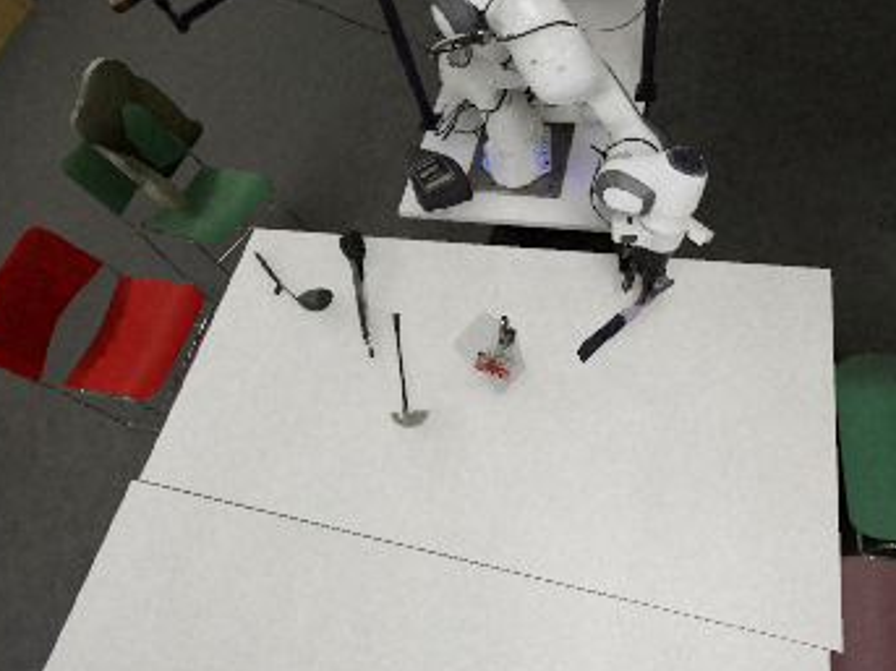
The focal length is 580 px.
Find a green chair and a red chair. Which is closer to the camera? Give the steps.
Green chair: pixel (207, 218), depth ≈ 214.8 cm
Red chair: pixel (24, 319), depth ≈ 189.3 cm
Depths: 189.3 < 214.8
Closer: red chair
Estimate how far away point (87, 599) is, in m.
1.29
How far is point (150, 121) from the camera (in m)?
2.10
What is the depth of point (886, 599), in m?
1.20
